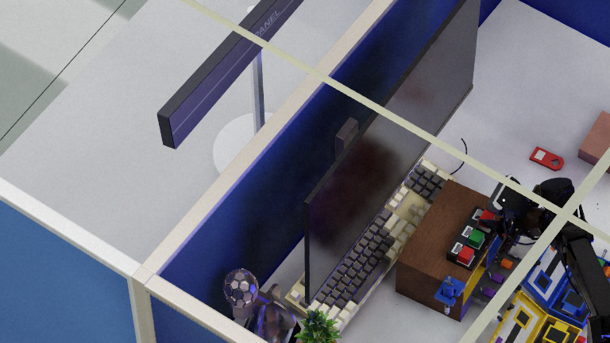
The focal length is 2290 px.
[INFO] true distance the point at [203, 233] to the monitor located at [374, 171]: 0.36 m
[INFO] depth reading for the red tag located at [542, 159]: 4.74 m
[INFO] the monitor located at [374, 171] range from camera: 4.32 m
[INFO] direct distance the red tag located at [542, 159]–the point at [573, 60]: 0.27 m
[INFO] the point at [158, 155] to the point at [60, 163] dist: 0.20 m
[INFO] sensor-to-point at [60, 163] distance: 4.76 m
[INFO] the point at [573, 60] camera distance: 4.89 m
